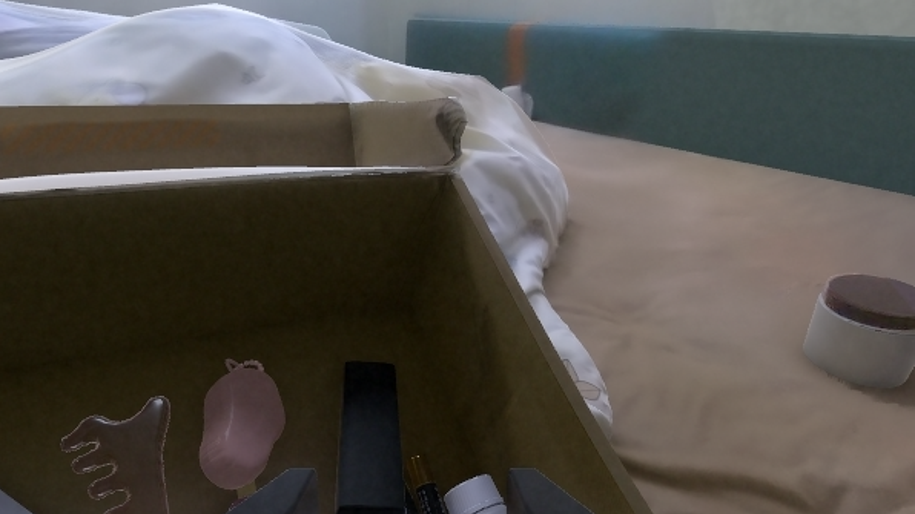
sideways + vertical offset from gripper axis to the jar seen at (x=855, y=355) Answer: The in-plane displacement from the gripper axis to the jar seen at (x=855, y=355) amounts to 31.0 cm to the right and 8.2 cm down.
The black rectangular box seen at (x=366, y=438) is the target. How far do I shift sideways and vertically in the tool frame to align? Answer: The alignment correction needed for the black rectangular box seen at (x=366, y=438) in the gripper frame is 2.3 cm to the left and 6.2 cm down.
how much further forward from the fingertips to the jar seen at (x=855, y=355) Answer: Along the gripper's pointing direction, the jar seen at (x=855, y=355) lies ahead of the fingertips by 28.7 cm.
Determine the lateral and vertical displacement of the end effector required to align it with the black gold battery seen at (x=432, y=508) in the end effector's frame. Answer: To line the gripper up with the black gold battery seen at (x=432, y=508) in its own frame, it should move 0.6 cm to the right and 9.8 cm down.
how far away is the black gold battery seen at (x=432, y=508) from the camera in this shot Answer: The distance between the camera and the black gold battery seen at (x=432, y=508) comes out to 23.9 cm.
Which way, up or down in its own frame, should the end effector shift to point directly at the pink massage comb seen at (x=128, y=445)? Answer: In the end effector's frame, pointing straight at the pink massage comb seen at (x=128, y=445) requires the gripper to move down.
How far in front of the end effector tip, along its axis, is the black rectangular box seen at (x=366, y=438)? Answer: Depth-wise, along the approach, the black rectangular box seen at (x=366, y=438) lies in front of the fingers by 13.4 cm.
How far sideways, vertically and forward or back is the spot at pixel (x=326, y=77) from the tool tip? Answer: Relative to the gripper's fingertips, the spot at pixel (x=326, y=77) is positioned 8.4 cm to the left, 12.7 cm up and 42.3 cm forward.
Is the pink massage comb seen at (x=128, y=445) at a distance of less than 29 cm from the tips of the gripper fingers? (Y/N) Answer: Y.
